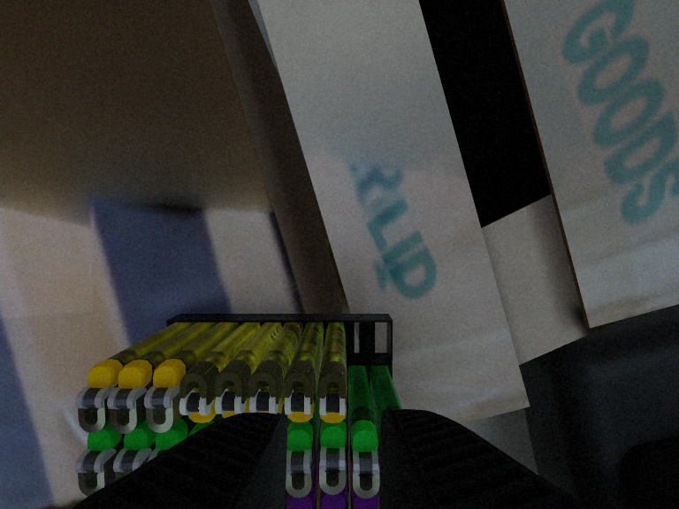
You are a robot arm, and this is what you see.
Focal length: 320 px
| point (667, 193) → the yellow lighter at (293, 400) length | 9.6 in |
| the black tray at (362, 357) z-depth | 7.3 in |
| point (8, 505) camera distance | 8.0 in |
